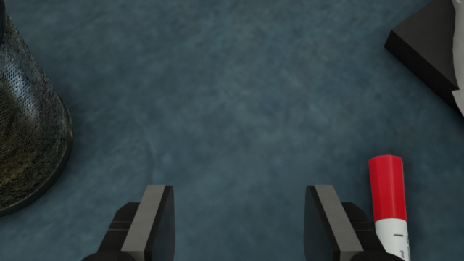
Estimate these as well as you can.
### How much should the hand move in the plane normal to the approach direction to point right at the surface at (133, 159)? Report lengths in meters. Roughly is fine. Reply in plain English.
The sideways and vertical offset from the gripper's axis to the surface at (133, 159) is 0.05 m to the left and 0.03 m down.

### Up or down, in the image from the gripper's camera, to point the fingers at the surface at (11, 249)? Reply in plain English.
It has to go down to point at the surface at (11, 249).

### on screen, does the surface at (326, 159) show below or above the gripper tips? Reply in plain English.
The surface at (326, 159) appears above the gripper tips in the frame.

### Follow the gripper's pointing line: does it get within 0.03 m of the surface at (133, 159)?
nope

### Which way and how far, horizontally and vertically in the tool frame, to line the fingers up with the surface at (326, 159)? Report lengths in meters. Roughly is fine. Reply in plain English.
The alignment correction needed for the surface at (326, 159) in gripper coordinates is 0.05 m to the right and 0.03 m down.

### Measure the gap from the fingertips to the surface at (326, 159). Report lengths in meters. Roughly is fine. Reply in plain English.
Something like 0.14 m.

